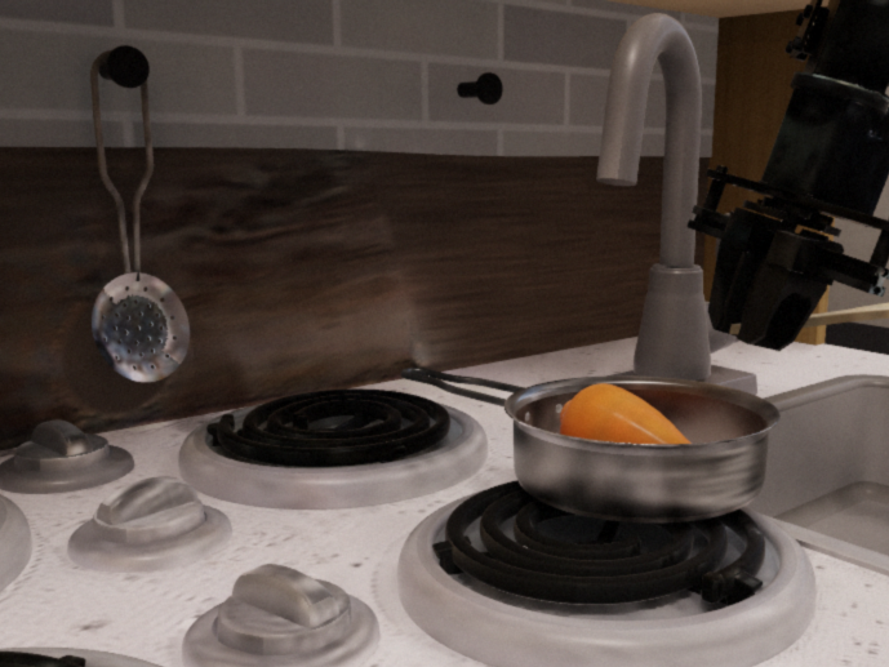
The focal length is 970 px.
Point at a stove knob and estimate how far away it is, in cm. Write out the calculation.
Location: (306, 618)
Endpoints: (219, 609), (350, 609)
Apparent size = 350 - 219 = 131 px
Actual size ≈ 3.6 cm
Distance from the camera = focal length * actual size / apparent size = 970 * 3.6 / 131 = 26.7 cm
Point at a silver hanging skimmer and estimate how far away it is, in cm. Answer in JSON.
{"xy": [130, 279], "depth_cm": 45.6}
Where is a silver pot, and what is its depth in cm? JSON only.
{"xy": [604, 475], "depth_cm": 30.8}
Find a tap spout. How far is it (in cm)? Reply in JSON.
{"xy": [625, 154], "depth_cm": 44.4}
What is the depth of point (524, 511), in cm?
32.6
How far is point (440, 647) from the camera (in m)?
0.275
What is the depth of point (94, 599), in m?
0.301
